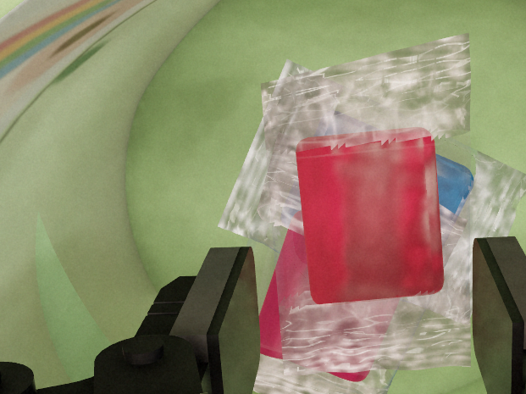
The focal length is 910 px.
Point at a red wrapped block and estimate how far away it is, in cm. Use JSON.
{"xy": [379, 145], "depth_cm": 19.2}
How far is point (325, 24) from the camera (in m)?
0.210
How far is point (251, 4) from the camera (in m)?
0.208
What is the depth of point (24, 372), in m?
0.110
